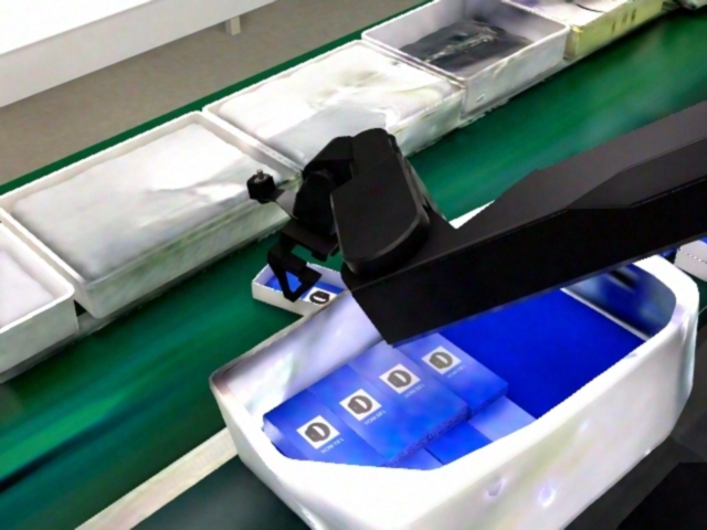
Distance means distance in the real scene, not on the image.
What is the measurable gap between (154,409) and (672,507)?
900 mm

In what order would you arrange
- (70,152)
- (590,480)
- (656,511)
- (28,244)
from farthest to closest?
(70,152) → (656,511) → (28,244) → (590,480)

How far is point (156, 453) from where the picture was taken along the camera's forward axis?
3.443 ft

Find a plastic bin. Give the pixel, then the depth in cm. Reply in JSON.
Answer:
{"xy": [534, 65], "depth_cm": 168.6}

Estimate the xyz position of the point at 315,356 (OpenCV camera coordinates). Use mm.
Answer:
(-42, 101, 1059)

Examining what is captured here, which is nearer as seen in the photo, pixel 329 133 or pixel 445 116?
pixel 329 133

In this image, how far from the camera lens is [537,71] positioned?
1.703 metres

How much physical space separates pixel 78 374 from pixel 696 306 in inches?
28.07

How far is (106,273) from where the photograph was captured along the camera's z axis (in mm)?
1208

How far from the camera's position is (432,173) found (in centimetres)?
147.1

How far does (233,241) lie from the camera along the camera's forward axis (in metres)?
1.326

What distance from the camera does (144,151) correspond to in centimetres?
141.3

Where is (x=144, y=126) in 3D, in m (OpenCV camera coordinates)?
(-0.349, -0.231, 1.587)

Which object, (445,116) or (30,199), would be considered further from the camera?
(445,116)

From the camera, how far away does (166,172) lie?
1.367 metres

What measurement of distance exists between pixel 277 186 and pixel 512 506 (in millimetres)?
615

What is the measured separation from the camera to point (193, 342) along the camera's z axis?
1.185 metres

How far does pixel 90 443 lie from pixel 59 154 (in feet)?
6.449
